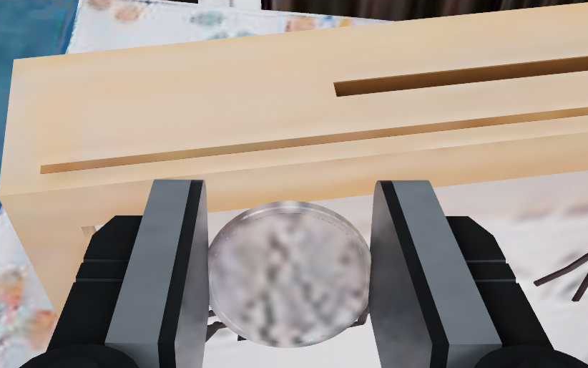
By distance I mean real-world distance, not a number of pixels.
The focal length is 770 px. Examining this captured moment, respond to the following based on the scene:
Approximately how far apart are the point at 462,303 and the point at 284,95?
3.75 inches

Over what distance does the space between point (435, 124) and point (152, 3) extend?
0.401m

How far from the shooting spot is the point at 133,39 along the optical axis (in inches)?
19.87

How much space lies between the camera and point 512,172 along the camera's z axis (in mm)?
169

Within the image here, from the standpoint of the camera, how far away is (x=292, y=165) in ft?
0.512

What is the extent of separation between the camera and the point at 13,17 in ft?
1.700

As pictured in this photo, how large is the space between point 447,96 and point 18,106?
0.092 meters

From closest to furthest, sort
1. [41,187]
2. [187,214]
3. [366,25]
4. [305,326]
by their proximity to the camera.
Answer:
[187,214]
[305,326]
[41,187]
[366,25]

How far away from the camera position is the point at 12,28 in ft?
1.677

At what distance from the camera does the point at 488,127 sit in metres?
0.162

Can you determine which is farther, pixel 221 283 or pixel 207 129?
pixel 207 129

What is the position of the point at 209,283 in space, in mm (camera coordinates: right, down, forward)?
(-12, 14, 113)

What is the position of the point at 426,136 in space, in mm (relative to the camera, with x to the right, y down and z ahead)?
(27, -10, 160)

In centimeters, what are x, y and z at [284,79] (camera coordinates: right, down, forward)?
(-0.2, -2.3, 17.0)

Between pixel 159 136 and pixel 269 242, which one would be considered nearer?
pixel 269 242

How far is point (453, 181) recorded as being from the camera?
0.553ft

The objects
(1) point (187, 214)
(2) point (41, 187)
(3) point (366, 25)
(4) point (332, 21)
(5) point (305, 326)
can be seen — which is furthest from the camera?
(4) point (332, 21)

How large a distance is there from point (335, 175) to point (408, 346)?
78 mm

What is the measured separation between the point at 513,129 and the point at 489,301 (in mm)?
82

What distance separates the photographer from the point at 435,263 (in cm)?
8.6

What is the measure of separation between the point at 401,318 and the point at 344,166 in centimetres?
7.3

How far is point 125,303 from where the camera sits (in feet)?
0.257
